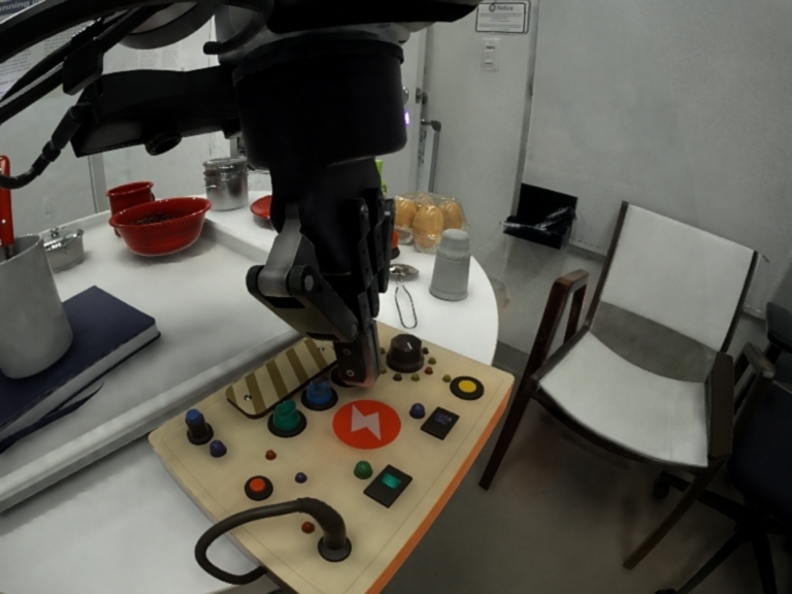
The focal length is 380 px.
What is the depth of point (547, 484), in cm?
97.5
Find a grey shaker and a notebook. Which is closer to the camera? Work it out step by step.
Grey shaker: pixel (451, 257), depth ≈ 38.6 cm
Notebook: pixel (94, 334), depth ≈ 25.8 cm
Comparison: 25.8 < 38.6
Answer: notebook
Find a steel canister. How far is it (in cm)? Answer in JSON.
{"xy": [219, 192], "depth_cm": 66.0}
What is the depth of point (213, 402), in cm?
20.7
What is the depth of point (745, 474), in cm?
44.6
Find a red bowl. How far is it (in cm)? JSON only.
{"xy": [161, 239], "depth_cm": 43.2}
